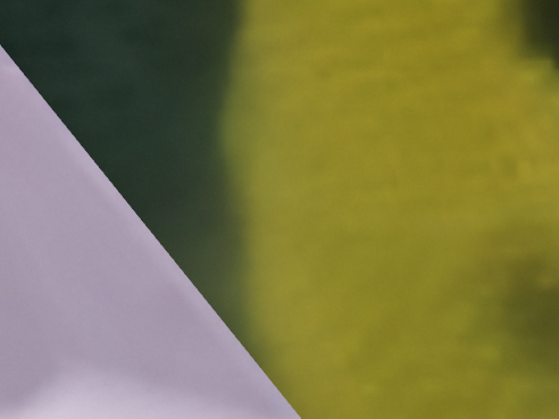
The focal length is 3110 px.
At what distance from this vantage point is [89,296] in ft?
1.321

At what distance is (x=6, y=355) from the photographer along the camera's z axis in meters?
0.397

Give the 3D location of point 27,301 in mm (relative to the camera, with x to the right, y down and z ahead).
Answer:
(-33, 12, 402)

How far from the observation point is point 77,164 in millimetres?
418

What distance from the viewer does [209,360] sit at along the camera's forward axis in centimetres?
39.9

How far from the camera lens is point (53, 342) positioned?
39.9cm

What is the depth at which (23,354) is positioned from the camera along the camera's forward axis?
1.305 ft

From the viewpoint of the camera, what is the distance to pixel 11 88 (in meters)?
0.425

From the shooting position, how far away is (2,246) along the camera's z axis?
40.7 centimetres

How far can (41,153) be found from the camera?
0.417 meters
